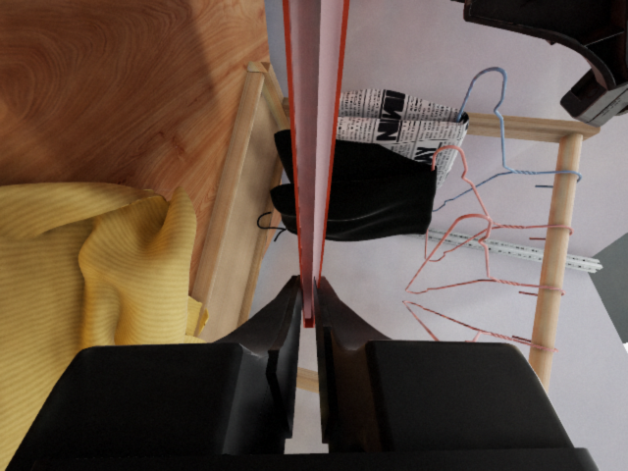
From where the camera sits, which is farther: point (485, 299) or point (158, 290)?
point (485, 299)

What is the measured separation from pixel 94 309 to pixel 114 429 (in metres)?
0.24

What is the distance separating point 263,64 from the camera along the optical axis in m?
0.44

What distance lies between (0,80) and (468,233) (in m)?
0.94

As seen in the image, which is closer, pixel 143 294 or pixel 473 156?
pixel 143 294

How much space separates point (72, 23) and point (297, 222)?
0.25 m

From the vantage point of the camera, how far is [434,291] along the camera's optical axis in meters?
0.72

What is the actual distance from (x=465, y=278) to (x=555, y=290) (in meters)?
0.33

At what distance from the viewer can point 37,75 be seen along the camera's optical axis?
0.18 meters

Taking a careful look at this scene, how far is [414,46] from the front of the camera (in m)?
0.50

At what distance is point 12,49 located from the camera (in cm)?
16.4

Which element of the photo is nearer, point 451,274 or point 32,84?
point 32,84

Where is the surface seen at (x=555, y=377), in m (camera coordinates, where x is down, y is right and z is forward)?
(0.319, 0.543, 0.589)

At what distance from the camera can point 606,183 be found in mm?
604

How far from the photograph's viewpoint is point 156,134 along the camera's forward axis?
0.938ft

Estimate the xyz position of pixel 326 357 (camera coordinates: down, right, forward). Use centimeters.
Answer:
(3.5, 0.4, 7.5)

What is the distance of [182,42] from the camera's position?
0.29 metres

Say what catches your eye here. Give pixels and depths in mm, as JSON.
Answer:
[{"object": "blue hanger", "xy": [512, 171], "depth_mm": 456}, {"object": "folder", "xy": [313, 82], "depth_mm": 54}]
